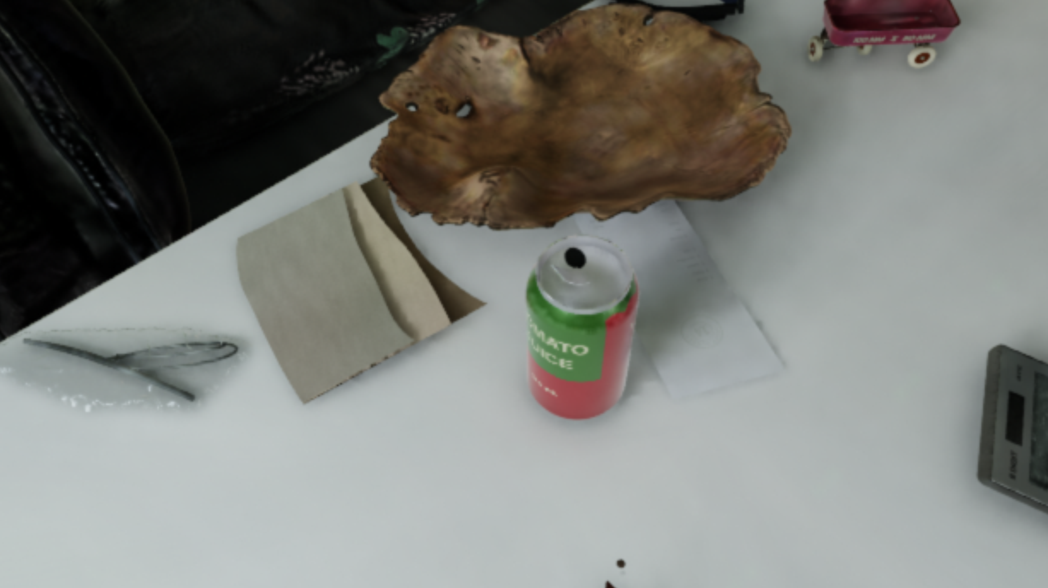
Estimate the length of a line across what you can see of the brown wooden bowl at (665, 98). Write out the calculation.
Real span ≈ 29.6 cm
Edges: (381, 143), (760, 91)
Span in the image = sqrt((760 - 381)^2 + (143 - 91)^2) = 383 px
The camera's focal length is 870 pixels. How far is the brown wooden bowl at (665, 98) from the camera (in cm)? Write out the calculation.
Depth = focal length * real span / span in the image = 870 * 29.6 / 383 = 67.2 cm
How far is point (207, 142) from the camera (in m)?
1.062
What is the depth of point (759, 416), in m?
0.569
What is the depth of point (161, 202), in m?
0.822
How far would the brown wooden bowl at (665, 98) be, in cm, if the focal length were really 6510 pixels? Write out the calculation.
Depth = focal length * real span / span in the image = 6510 * 29.6 / 383 = 503.1 cm
